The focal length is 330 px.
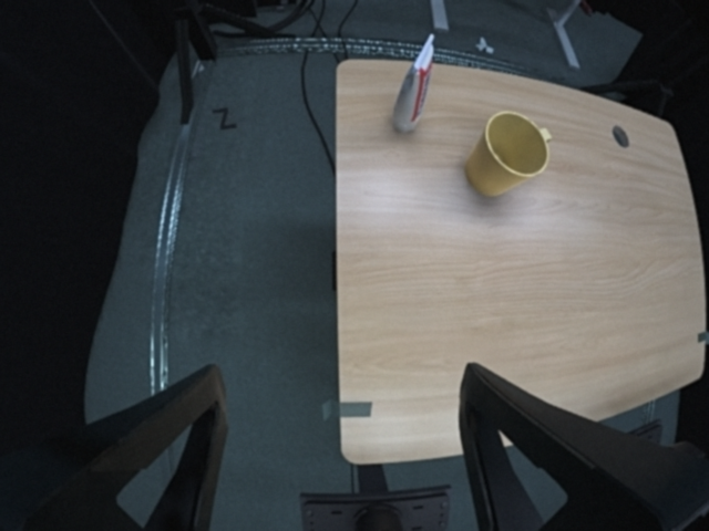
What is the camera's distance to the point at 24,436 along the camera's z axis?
1.815ft

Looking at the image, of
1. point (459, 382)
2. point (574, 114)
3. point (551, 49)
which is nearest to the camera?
point (459, 382)

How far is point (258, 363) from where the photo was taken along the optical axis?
98.0 cm

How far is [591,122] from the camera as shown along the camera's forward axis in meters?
0.459

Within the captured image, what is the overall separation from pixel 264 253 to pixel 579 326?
88.8cm

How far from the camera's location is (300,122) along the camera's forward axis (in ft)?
3.565

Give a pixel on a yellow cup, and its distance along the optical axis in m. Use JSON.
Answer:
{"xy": [496, 162], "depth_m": 0.335}

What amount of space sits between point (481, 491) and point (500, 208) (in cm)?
42.3

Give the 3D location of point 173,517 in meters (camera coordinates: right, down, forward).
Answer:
(-0.049, 0.068, 0.060)

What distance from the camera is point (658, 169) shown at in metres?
0.457

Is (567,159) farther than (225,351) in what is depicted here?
No

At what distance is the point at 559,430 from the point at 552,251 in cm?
45.5

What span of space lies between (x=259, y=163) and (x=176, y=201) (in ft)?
1.040

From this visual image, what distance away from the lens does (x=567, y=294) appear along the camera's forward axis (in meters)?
0.418

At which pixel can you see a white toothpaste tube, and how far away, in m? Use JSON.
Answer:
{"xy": [402, 117], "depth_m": 0.400}

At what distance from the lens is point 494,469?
0.074 metres

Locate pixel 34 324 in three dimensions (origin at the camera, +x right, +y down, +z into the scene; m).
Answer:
(-0.930, 0.172, 0.622)

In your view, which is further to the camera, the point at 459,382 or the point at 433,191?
the point at 433,191

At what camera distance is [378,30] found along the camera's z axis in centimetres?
116.6
